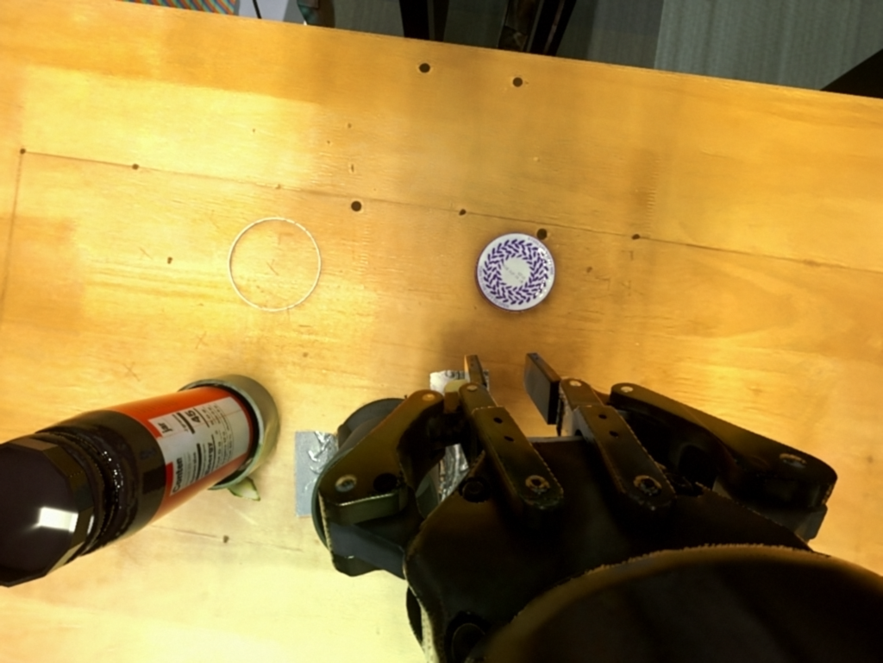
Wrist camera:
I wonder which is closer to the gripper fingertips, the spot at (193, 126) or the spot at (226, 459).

the spot at (226, 459)

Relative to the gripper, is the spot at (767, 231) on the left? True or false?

false

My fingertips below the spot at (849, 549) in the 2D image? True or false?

false

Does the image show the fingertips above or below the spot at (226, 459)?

above

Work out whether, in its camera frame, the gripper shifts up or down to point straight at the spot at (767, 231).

up

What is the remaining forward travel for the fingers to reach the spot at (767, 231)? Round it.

about 0.10 metres

